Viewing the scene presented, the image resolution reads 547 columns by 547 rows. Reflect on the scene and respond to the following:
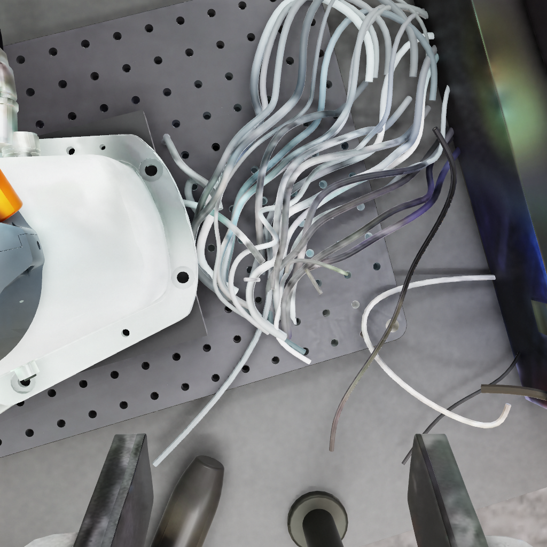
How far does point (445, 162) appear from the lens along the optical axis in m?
0.520

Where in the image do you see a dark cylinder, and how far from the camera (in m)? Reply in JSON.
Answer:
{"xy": [199, 508], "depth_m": 0.472}

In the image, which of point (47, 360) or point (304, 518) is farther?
point (304, 518)

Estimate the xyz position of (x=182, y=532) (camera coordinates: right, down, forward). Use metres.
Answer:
(-0.070, 0.201, 0.471)

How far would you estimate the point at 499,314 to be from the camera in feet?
1.738

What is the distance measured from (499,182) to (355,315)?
0.152 metres

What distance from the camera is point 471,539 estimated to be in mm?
110

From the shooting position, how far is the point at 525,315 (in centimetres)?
48.5

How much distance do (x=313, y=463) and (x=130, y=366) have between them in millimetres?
177

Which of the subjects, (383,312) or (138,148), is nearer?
(138,148)

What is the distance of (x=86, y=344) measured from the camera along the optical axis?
0.430 metres

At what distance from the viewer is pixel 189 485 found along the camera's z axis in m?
0.476

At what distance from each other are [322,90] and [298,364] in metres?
0.220

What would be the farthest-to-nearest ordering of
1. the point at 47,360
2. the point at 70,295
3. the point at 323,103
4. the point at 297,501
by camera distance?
the point at 297,501 → the point at 323,103 → the point at 47,360 → the point at 70,295

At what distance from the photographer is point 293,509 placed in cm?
51.0

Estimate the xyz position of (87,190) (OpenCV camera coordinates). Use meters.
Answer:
(-0.111, -0.049, 0.362)

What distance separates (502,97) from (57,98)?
13.05 inches

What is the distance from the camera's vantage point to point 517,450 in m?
0.537
